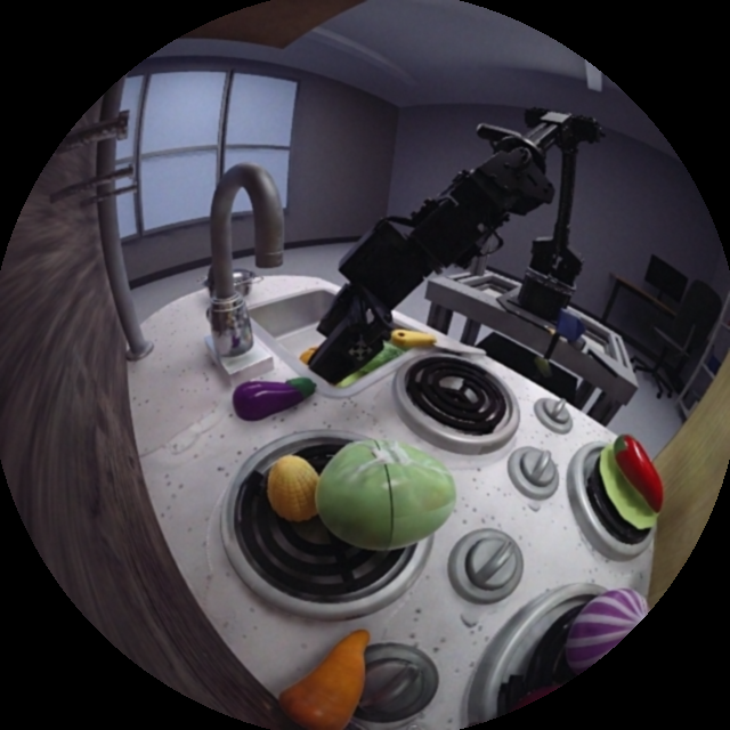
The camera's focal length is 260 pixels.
The knife at (x=399, y=340) and the yellow corn at (x=288, y=475): which of them is farther from the lens?
Answer: I'd go with the knife.
What is the depth value of the green cabbage at (x=362, y=512)?
Answer: Its depth is about 90 millimeters.
how much farther is the purple eggplant at (x=267, y=395) compared to the orange toy at (x=349, y=649)
Answer: Depth difference is 138 millimeters.
What distance is there between the green cabbage at (x=362, y=512) and pixel (x=488, y=325)?
Answer: About 434 millimeters apart.
Check which of pixel (x=488, y=325) and pixel (x=275, y=560) is farther from the camera.
Answer: Pixel (x=488, y=325) sits farther back.
